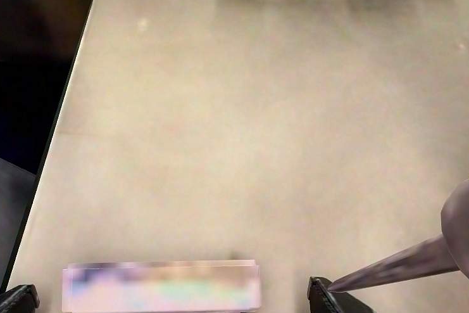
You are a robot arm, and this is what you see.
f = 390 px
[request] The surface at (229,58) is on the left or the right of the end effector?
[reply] right
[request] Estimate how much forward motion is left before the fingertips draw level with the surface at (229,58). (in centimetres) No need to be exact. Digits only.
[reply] 9
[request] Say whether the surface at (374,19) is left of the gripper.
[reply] No.
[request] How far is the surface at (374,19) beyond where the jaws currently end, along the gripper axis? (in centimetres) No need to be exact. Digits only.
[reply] 11
